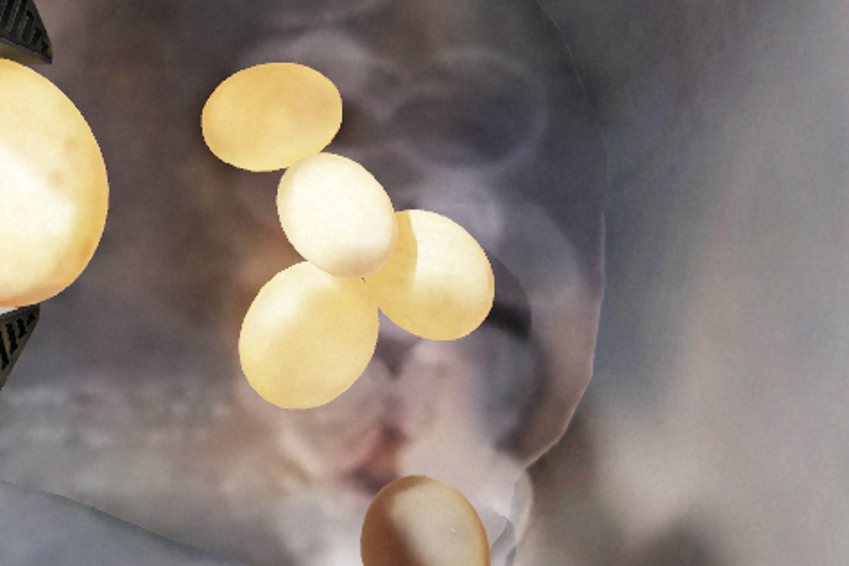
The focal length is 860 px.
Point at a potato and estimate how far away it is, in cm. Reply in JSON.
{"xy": [6, 217], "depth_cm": 17.4}
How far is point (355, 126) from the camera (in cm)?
33.3
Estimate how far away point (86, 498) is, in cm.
32.8
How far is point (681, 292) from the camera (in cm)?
28.5
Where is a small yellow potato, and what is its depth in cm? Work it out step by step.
Location: (305, 317)
Edge pixels: (243, 318), (370, 358)
Apparent size = √((370 - 243)² + (358 - 318)²) = 133 px
Actual size ≈ 4.8 cm
Depth = focal length × actual size / apparent size = 860 × 4.8 / 133 = 31.0 cm
